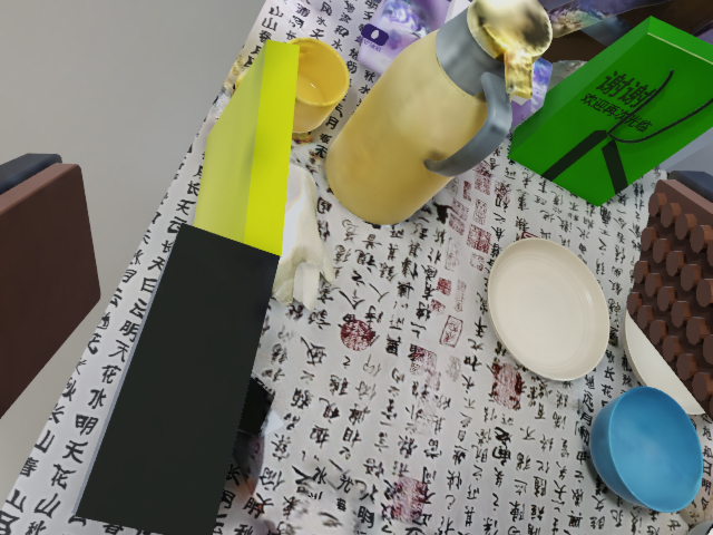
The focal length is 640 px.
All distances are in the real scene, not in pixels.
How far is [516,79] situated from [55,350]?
52.5 centimetres

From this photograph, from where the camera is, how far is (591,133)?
0.859m

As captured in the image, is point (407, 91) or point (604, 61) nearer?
point (407, 91)

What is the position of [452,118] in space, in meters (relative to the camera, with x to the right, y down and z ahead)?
(0.093, -0.144, 0.617)

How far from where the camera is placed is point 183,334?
44.5cm

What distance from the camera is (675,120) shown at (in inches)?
32.02

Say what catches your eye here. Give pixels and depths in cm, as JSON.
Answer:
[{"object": "yellow green box", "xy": [227, 178], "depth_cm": 60.7}, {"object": "beige plate", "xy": [523, 298], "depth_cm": 85.1}, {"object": "green paper bag", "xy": [633, 103], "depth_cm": 80.2}, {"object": "blue bowl", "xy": [642, 438], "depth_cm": 84.2}, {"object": "black box", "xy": [205, 353], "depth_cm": 44.6}, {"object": "yellow thermos jug", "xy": [442, 84], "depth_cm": 60.2}]

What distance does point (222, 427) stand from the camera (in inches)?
17.10

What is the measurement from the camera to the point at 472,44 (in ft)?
1.862

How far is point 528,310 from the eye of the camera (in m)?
0.847

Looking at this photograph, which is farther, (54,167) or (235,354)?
(235,354)

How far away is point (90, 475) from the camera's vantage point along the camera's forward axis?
39.5cm

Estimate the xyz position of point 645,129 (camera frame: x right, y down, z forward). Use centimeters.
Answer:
(37.9, -18.0, 83.3)

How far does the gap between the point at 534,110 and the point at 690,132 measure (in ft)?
0.653

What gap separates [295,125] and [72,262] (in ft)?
2.350

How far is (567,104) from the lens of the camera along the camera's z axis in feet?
2.711

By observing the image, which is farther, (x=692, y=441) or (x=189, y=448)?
(x=692, y=441)

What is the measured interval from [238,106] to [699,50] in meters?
0.528
